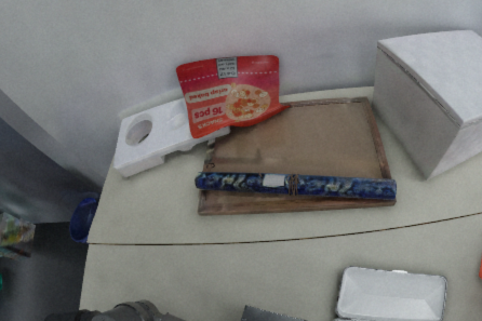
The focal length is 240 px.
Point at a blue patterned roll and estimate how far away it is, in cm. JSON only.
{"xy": [353, 186], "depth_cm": 39.2}
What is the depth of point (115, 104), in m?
0.643
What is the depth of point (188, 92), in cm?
55.2
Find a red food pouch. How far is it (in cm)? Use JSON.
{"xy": [232, 95], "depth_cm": 52.1}
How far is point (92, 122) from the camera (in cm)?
70.4
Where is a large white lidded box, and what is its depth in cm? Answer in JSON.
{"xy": [429, 114], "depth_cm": 32.4}
